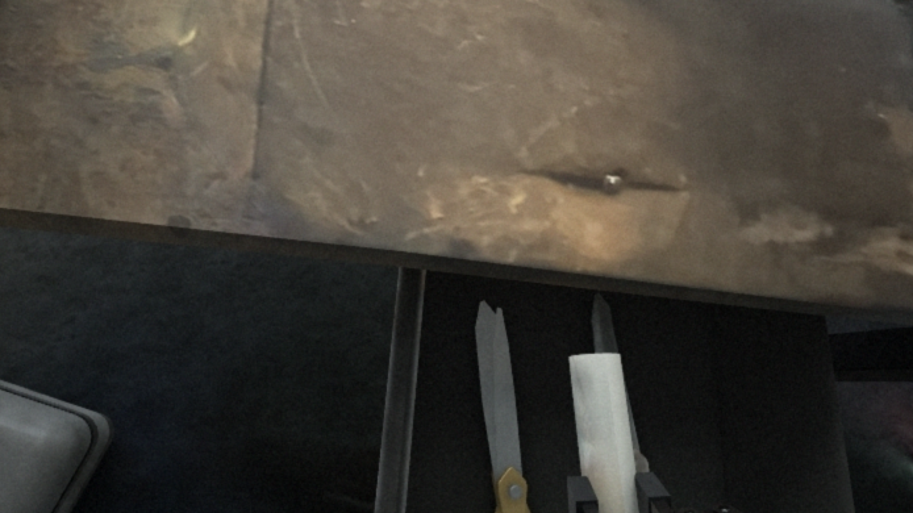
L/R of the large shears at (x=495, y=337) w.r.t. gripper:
left
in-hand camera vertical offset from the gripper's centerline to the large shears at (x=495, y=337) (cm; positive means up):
+1.5
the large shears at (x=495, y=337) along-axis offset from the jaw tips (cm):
22.1
